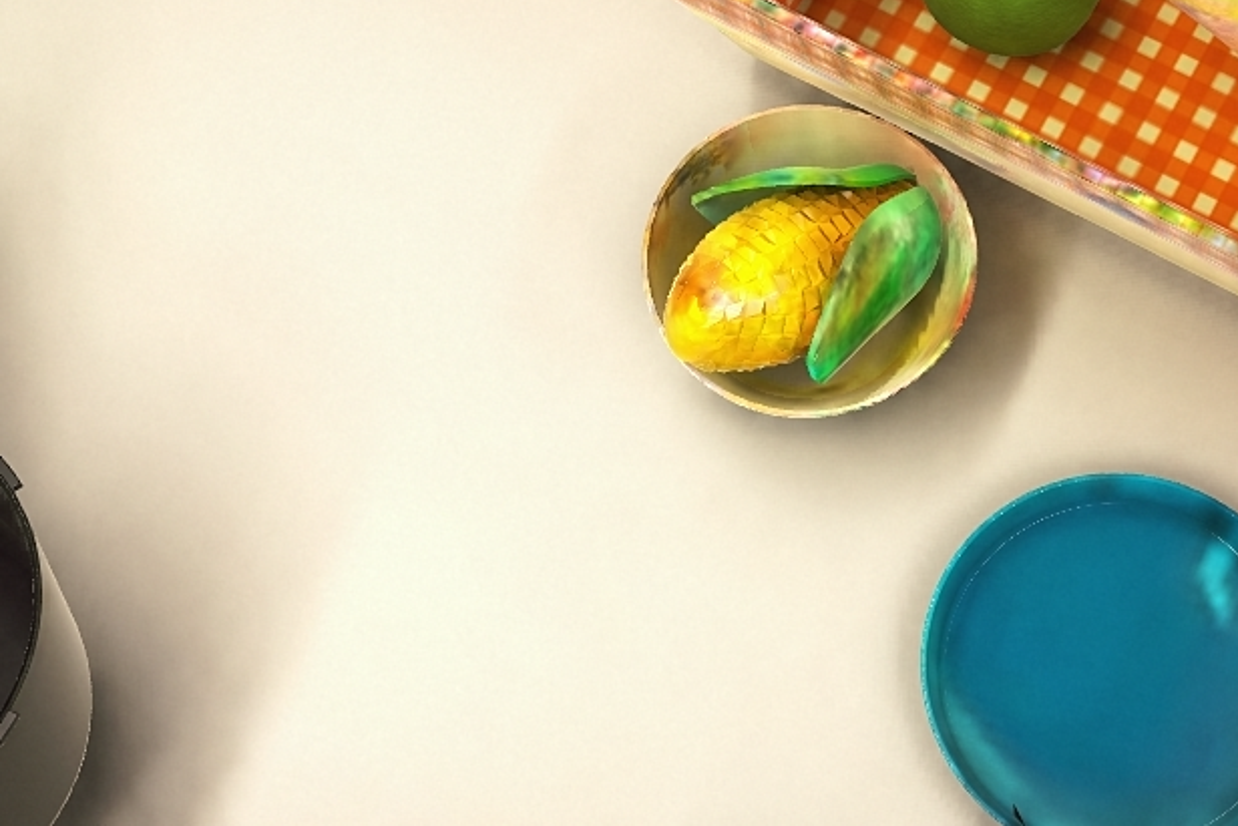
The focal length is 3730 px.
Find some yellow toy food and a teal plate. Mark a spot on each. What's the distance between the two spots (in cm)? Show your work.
Yellow toy food: pixel (776, 242), depth: about 91.1 cm
Teal plate: pixel (1042, 652), depth: about 93.1 cm
Difference across the image: about 12.1 cm
Depth difference = 93.1 - 91.1 = 2.0 cm
Distance = sqrt(difference across the image^2 + depth difference^2) = sqrt(12.1^2 + 2.0^2) = 12.3 cm
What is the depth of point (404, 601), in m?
0.937
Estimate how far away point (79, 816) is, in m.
0.920
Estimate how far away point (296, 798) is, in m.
0.921
